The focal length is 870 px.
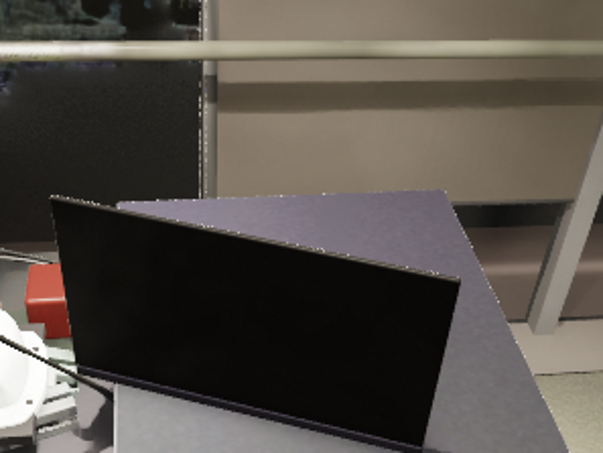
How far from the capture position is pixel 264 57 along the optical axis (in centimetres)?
175.3

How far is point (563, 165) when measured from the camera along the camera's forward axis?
2173 millimetres

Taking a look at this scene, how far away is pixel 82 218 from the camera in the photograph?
0.756 m

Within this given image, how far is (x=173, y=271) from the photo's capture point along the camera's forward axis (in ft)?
2.510

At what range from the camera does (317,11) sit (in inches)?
72.46

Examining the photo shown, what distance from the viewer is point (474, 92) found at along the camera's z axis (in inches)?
79.20

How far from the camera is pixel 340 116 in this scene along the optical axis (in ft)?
6.558

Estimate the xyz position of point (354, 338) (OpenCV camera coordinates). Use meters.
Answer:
(0.046, 0.098, 0.758)

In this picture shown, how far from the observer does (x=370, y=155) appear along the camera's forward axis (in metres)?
2.073

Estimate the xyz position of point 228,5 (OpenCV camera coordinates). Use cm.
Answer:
(-15.0, -44.9, 180.4)

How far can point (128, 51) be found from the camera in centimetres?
170.3

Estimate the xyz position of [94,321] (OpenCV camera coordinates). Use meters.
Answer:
(-0.199, 0.092, 0.830)
